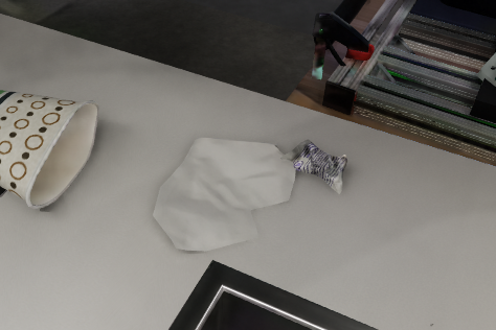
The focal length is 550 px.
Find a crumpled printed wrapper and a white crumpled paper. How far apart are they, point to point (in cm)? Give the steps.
Crumpled printed wrapper: at (325, 162), depth: about 45.6 cm
White crumpled paper: at (216, 187), depth: about 45.0 cm
Offset across the image: about 9.3 cm
Depth offset = 45.6 - 45.0 = 0.6 cm
Straight-line distance = sqrt(offset across the image^2 + depth offset^2) = sqrt(9.3^2 + 0.6^2) = 9.3 cm
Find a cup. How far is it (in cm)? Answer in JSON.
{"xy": [21, 151], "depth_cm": 41.4}
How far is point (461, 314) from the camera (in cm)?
38.2
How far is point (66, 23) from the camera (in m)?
2.243
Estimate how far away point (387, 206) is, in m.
0.449
